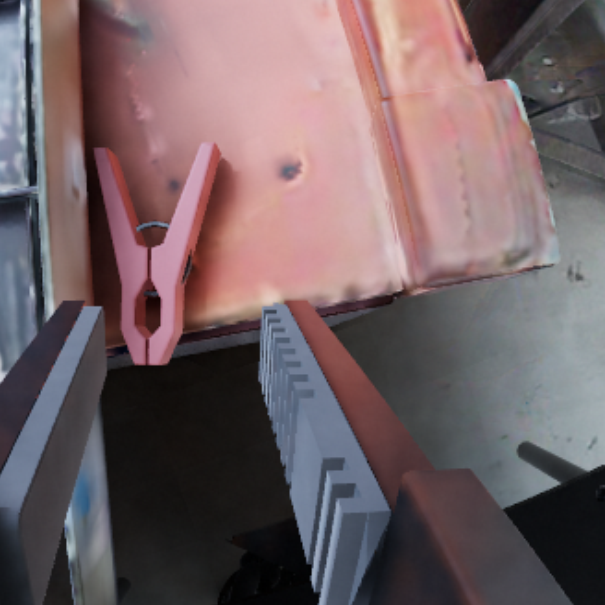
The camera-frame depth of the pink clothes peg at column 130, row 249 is 137 millimetres.
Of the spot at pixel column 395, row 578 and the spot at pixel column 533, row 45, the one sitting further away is the spot at pixel column 533, row 45.
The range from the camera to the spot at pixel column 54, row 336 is 74 millimetres.
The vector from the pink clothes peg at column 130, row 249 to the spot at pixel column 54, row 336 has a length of 65 millimetres.
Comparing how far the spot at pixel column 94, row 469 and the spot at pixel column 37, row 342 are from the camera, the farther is the spot at pixel column 94, row 469.
